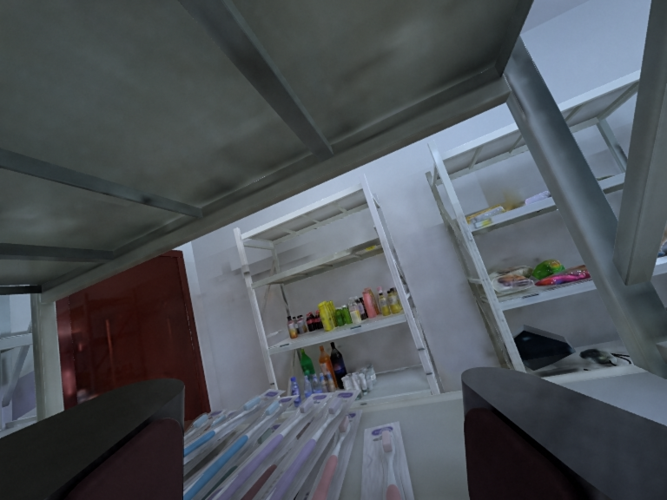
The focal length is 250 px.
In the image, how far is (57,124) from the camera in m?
0.253

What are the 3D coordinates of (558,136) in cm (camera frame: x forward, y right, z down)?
(31.8, 28.6, -14.4)

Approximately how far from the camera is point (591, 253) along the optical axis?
0.300 metres

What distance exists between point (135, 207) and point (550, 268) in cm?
202.5

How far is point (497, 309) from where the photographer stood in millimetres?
1416

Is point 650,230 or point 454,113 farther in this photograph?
point 454,113

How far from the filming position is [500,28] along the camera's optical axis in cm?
29.2

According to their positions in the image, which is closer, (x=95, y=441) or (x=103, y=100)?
(x=95, y=441)

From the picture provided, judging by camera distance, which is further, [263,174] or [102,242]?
[102,242]

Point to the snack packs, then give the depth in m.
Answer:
(512, 285), 1.480 m

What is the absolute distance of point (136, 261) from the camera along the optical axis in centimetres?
55.0

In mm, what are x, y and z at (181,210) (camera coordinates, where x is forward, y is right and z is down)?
(447, -272, -71)

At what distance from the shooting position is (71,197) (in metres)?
0.363

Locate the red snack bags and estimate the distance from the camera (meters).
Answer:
(571, 273), 1.353 meters

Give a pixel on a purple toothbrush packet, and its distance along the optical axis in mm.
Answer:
[299,463], 255 mm

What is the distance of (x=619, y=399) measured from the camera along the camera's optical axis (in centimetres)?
24.5

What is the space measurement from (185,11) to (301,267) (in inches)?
68.57

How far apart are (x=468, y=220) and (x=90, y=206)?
171.9 cm

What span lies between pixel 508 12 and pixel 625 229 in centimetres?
26.5

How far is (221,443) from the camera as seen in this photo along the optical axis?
1.329 ft
